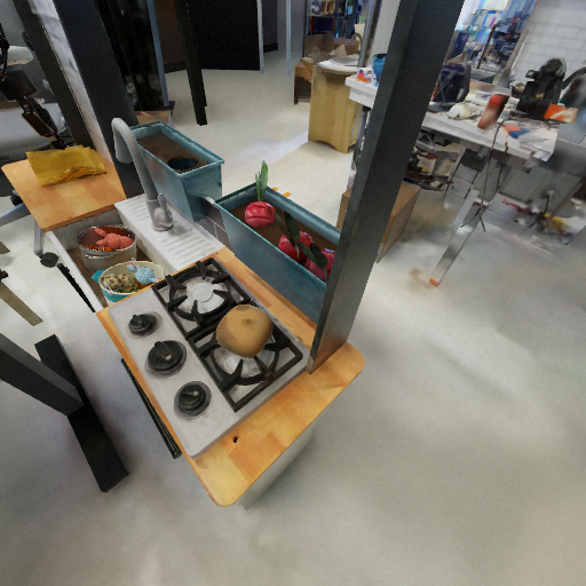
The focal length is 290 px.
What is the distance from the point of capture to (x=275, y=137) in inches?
97.69

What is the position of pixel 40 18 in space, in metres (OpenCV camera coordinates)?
(-0.615, -0.668, 0.698)

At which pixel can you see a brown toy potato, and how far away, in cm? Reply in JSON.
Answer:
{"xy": [253, 329], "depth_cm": 40.1}

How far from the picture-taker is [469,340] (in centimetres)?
119.3

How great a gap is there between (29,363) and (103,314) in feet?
1.36

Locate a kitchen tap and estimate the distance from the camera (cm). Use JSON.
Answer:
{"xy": [127, 153], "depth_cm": 61.4}

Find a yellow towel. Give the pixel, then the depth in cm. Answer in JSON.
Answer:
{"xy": [77, 160], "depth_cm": 80.6}

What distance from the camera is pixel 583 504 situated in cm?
83.6

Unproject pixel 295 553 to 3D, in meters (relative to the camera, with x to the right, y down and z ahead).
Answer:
(0.007, 0.673, 0.740)

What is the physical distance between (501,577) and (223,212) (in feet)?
3.60

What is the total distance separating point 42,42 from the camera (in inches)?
28.44

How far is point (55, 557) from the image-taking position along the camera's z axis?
2.349ft

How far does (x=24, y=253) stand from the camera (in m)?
1.42

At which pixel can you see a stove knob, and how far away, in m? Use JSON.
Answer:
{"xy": [169, 357], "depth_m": 0.420}

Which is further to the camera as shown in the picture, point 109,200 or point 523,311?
point 523,311

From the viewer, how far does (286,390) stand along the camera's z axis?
1.420 ft

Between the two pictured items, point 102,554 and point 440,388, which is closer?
point 102,554

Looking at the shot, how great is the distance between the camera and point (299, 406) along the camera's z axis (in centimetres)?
41.8

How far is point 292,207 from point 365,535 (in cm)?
86.8

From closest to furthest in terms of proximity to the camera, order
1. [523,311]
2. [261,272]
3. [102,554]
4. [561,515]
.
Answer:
[261,272] → [102,554] → [561,515] → [523,311]

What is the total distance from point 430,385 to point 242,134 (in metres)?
2.44
